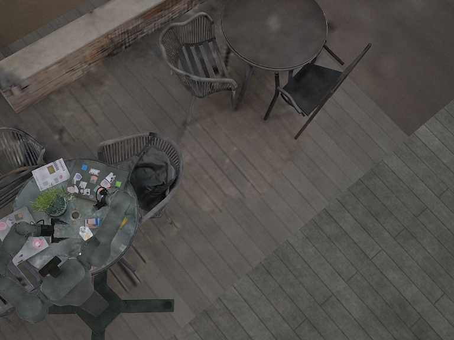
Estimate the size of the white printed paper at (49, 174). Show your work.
Actual span ≈ 20.5 cm
Edge pixels: (36, 181), (66, 167)
Apparent span = √((66 - 36)² + (181 - 167)²) = 33 px
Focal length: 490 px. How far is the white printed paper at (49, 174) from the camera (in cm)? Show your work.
Depth = focal length · actual span / apparent span = 490 · 20.5 / 33 = 304.4 cm
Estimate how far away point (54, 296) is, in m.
2.36
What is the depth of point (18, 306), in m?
2.34
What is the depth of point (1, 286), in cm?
239.9
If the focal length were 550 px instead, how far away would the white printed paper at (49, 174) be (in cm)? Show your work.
Depth = focal length · actual span / apparent span = 550 · 20.5 / 33 = 341.7 cm
